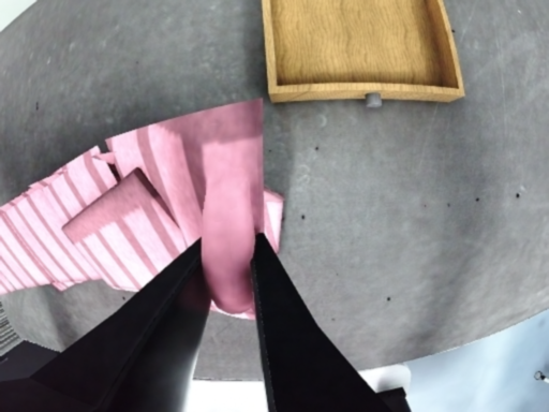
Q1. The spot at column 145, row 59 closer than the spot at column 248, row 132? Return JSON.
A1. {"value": false}

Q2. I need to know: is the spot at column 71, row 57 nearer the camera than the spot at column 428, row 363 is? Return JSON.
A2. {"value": true}

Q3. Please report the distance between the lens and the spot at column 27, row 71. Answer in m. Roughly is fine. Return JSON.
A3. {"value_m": 0.32}

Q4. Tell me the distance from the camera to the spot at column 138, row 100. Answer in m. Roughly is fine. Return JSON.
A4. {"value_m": 0.31}

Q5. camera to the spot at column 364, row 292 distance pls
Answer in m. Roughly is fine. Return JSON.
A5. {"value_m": 0.33}

